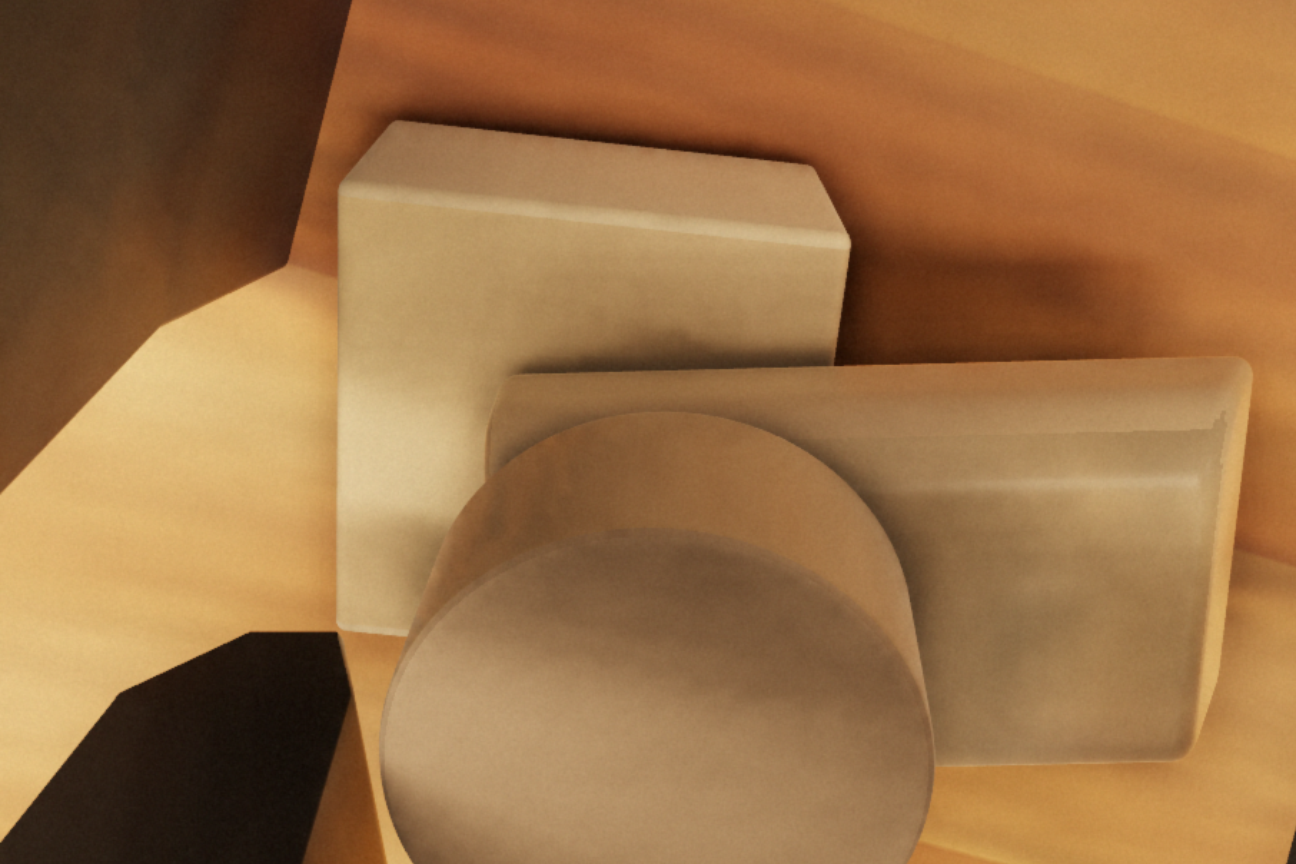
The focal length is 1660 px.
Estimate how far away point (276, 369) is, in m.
0.115
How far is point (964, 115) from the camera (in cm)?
10.7
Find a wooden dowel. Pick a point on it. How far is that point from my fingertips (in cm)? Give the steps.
Where the fingertips would meet: pixel (841, 768), depth: about 9.4 cm
Wooden dowel: pixel (715, 690), depth: about 7.8 cm
Ahead = object depth - fingertip depth = 7.8 - 9.4 = -1.6 cm
Right of the fingertips: about -0.7 cm
Down from the fingertips: about -0.6 cm
Distance = sqrt(ahead^2 + right^2 + down^2) = sqrt((-1.6)^2 + (-0.7)^2 + (-0.6)^2) = 1.8 cm
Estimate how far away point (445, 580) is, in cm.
7.9
